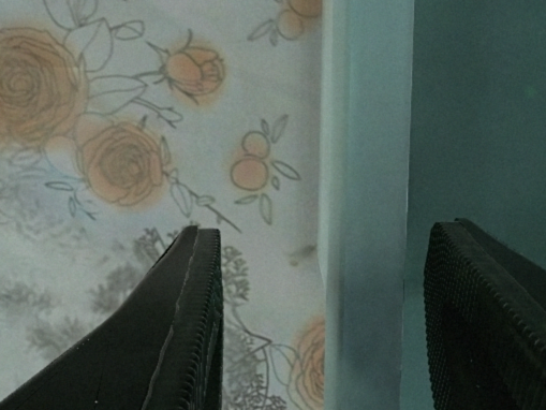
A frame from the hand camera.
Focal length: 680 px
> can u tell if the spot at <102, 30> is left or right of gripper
Left.
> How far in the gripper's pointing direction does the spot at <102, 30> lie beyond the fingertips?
13.2 cm.
